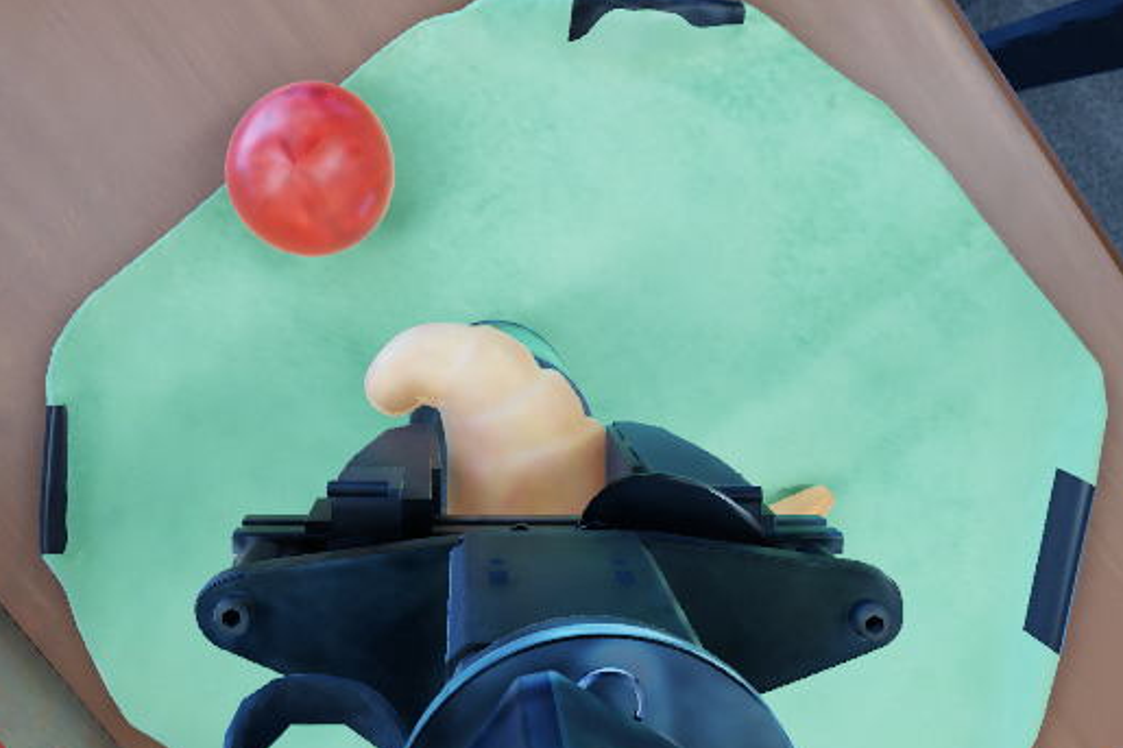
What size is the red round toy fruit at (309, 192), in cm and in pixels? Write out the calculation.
Actual size ≈ 4.5 cm
Edges: (309, 81), (309, 256)
Apparent size = 256 - 81 = 175 px
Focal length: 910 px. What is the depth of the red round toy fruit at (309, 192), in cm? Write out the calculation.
Distance from the camera = focal length * actual size / apparent size = 910 * 4.5 / 175 = 23.4 cm
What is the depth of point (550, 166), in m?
0.266
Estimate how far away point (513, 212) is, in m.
0.267
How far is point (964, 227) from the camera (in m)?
0.267
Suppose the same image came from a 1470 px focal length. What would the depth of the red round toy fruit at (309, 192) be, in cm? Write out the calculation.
Distance from the camera = focal length * actual size / apparent size = 1470 * 4.5 / 175 = 37.8 cm
